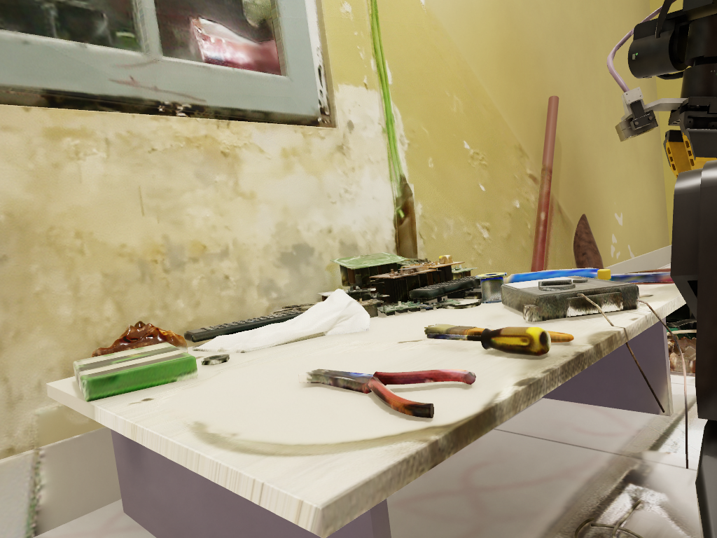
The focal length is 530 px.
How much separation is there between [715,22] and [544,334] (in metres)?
0.467

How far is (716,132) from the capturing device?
0.627 m

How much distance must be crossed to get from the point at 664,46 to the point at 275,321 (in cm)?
67.1

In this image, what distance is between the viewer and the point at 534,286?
0.735 m

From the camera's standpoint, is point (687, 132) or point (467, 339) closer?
point (467, 339)

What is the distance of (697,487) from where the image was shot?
10.8cm

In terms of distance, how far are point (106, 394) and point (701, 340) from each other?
21.88 inches

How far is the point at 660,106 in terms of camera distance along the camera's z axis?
68.3 cm

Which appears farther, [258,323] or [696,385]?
[258,323]

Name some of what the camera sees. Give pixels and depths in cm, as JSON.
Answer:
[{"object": "red handled pliers", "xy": [323, 377], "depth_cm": 48.8}, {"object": "green box", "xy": [138, 362], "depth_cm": 59.0}, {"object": "analog multimeter", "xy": [535, 305], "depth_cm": 65.6}, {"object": "white cloth rag", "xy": [325, 314], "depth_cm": 78.1}, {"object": "yellow handled screwdriver", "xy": [528, 343], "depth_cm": 49.6}, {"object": "solder wire spool", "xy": [489, 291], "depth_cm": 85.3}]

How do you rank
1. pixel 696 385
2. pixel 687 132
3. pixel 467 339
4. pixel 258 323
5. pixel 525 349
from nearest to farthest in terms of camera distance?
1. pixel 696 385
2. pixel 525 349
3. pixel 467 339
4. pixel 687 132
5. pixel 258 323

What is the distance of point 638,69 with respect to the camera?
2.405 feet

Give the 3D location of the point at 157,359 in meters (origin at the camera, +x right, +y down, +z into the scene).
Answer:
(-0.228, 0.102, 0.597)

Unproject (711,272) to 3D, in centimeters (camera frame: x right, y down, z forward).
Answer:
(8.1, 0.1, 12.1)

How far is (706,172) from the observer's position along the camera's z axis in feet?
0.434

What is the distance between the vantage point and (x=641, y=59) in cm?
72.1

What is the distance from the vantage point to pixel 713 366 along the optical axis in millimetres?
114

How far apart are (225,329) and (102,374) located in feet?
0.854
